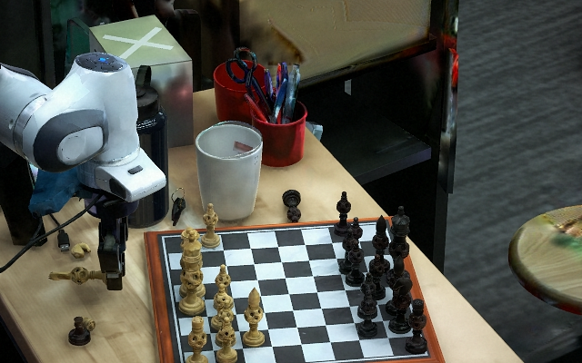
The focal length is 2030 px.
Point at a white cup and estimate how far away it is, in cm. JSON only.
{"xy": [223, 161], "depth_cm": 295.6}
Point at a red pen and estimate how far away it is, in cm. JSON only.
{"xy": [255, 105], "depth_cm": 313.9}
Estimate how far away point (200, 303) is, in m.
2.795
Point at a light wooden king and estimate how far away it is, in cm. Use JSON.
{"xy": [193, 248], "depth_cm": 274.4}
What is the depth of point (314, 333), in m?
2.761
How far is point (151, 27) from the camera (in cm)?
322.0
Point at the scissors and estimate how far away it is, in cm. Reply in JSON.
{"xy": [244, 66], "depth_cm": 315.1}
